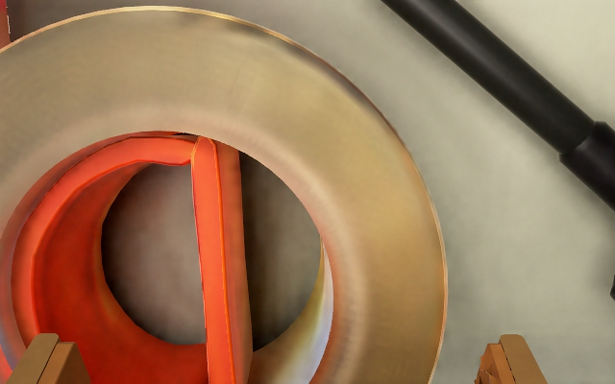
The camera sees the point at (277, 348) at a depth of 16.0 centimeters.
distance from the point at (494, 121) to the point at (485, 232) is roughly 3.5 centimeters
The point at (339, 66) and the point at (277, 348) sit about 8.7 centimeters from each other.
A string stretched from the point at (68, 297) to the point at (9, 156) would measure 4.6 centimeters.
